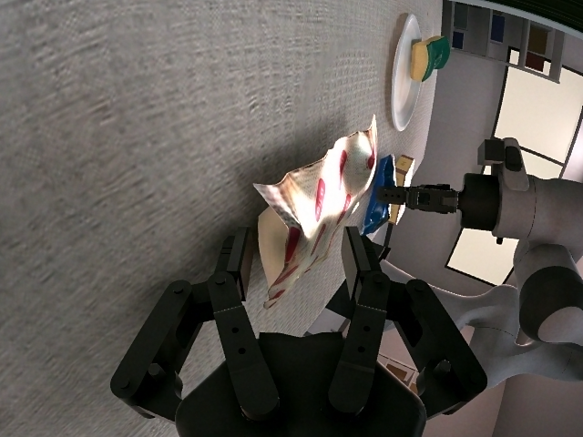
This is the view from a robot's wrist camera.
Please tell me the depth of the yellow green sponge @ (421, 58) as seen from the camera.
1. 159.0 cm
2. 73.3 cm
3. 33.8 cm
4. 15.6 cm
3
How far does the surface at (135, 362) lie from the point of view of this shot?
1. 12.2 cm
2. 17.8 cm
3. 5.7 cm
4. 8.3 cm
4
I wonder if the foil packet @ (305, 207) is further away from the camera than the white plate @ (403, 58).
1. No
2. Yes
1
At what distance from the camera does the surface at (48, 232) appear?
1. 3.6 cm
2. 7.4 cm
2
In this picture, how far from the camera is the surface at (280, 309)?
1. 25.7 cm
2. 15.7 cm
1
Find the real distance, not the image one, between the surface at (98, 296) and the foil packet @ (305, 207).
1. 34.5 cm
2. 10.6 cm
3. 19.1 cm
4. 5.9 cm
2
